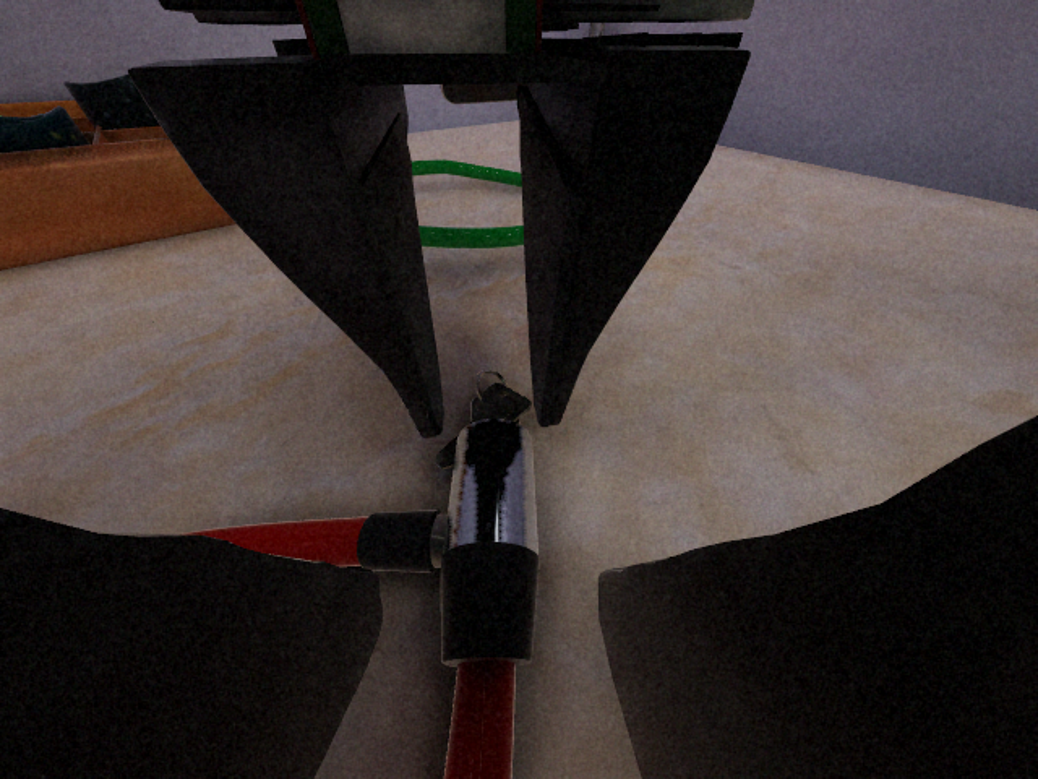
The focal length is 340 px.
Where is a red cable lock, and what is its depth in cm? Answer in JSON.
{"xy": [484, 570], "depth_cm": 7.6}
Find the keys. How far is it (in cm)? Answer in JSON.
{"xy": [485, 404], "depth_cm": 12.3}
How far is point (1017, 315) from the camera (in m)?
0.197
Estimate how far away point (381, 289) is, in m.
0.067
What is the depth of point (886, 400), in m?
0.148
